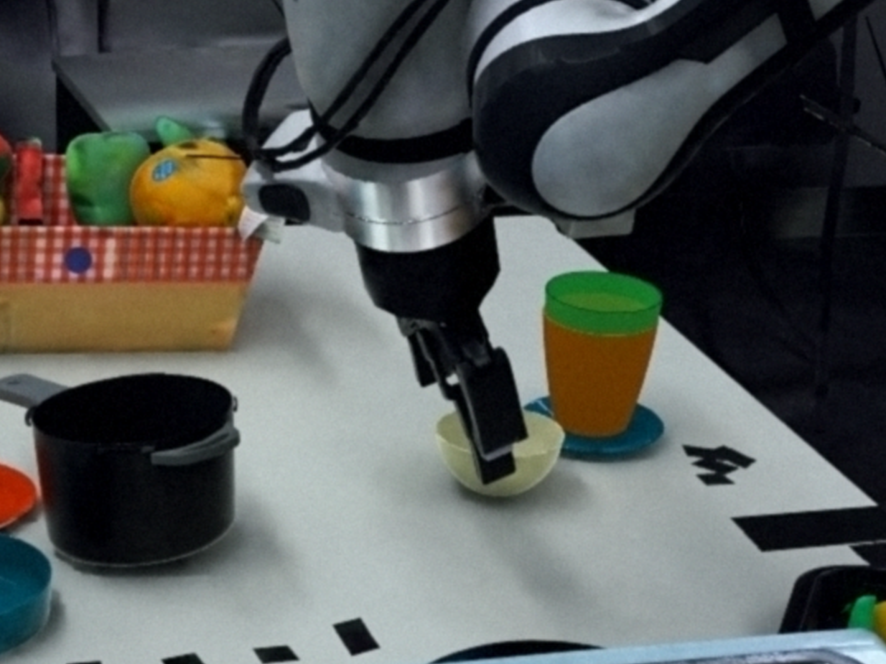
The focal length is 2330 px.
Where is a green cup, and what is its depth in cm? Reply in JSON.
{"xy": [605, 315], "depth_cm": 150.6}
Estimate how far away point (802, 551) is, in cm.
143.2
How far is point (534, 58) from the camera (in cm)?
104.9
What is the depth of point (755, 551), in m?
1.427
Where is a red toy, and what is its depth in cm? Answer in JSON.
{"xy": [33, 200], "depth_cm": 167.7}
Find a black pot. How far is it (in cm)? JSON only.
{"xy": [132, 478], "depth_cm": 129.4}
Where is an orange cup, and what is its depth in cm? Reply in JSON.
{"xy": [605, 407], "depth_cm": 154.1}
